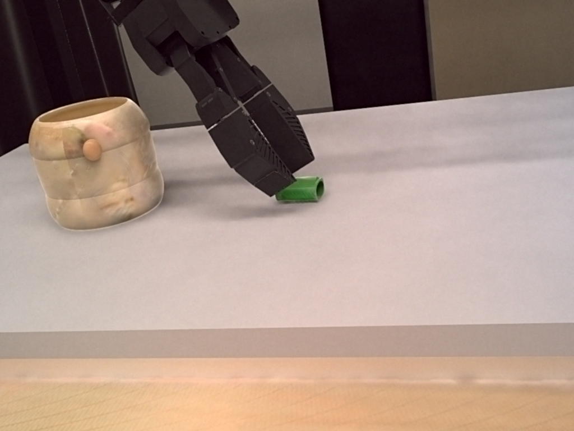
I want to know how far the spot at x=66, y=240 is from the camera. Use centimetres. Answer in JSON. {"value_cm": 59}
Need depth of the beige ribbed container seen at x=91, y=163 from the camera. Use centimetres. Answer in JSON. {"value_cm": 58}
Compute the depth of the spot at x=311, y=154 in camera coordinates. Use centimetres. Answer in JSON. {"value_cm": 60}
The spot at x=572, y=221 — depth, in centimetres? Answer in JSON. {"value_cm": 47}
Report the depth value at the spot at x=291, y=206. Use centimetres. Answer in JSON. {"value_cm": 58}
